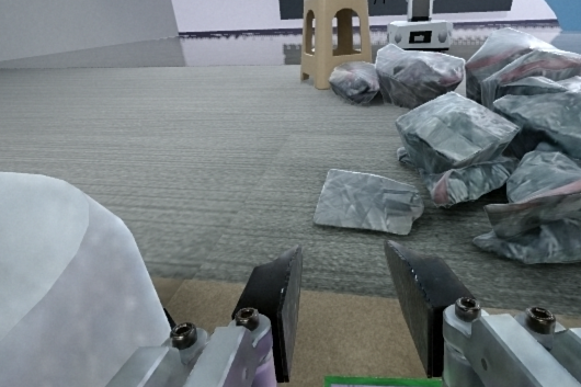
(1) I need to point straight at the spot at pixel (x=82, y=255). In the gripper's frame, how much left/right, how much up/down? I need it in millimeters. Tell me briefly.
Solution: Go 143 millimetres left and 20 millimetres down.
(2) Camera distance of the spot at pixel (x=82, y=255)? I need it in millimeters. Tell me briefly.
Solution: I'd estimate 175 millimetres.
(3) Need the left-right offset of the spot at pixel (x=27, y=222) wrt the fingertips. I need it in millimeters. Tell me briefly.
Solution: 179 millimetres left or so.
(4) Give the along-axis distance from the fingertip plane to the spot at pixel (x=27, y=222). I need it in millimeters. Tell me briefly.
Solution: 41 millimetres along the approach axis.
